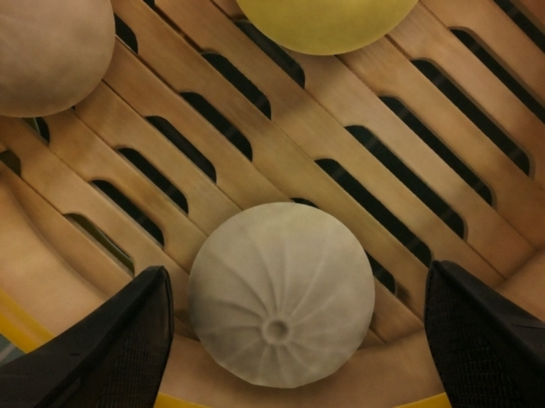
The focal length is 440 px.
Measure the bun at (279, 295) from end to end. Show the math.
True size ≈ 4.9 cm
Edge pixels: (215, 361), (347, 228)
Apparent size = √((347 − 215)² + (361 − 228)²) = 187 px
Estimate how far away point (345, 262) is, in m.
0.110
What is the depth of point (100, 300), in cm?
14.4
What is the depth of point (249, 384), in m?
0.130
